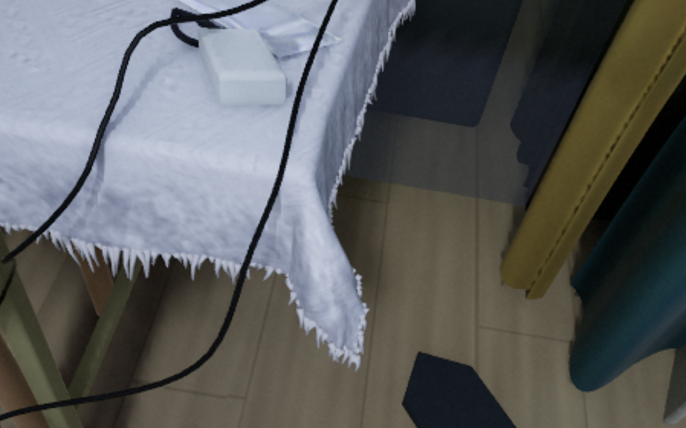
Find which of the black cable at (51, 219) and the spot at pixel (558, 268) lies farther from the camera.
The spot at pixel (558, 268) is the more distant one.
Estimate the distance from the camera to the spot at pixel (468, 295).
1.243 meters, roughly.
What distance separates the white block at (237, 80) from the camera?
Looks like 0.401 meters.
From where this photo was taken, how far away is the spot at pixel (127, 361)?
I'd say 1.091 meters.
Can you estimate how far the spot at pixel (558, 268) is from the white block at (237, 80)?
Estimated: 0.878 meters.
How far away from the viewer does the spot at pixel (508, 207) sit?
Around 1.398 meters.
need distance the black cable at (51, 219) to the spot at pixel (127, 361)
Estimated: 0.767 meters.
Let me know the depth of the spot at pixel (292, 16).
It's about 0.478 meters away.
